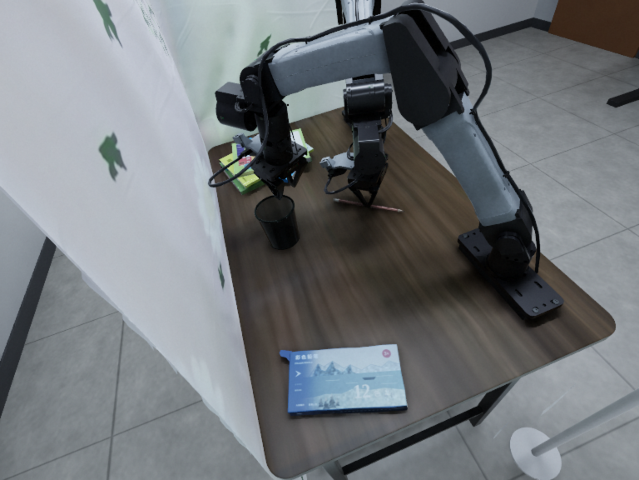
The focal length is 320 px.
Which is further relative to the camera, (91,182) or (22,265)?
(22,265)

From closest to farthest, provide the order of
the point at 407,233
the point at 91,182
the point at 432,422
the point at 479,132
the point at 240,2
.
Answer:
the point at 91,182 < the point at 479,132 < the point at 407,233 < the point at 240,2 < the point at 432,422

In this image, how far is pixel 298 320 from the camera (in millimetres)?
616

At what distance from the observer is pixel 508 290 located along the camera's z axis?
56.2 cm

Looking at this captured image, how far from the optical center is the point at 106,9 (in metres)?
0.296

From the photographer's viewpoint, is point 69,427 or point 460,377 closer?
point 460,377

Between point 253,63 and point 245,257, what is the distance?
0.408 meters

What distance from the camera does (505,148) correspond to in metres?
2.049

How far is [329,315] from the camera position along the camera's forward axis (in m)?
0.613

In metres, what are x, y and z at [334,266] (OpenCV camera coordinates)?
(0.031, 0.056, 0.690)

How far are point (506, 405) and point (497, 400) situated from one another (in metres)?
0.313

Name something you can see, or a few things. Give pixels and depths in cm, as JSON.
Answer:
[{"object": "blue landscape box", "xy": [381, 377], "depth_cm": 50.8}, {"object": "black mesh pen cup", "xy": [276, 217], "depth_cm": 77.1}]

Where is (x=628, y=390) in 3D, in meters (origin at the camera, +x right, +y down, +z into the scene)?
(1.043, 0.507, 1.089)

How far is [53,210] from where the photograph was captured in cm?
16.8

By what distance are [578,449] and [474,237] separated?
896mm

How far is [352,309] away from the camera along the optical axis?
614 millimetres

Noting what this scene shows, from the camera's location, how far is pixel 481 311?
0.574 meters

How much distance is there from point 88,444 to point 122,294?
4.810 ft
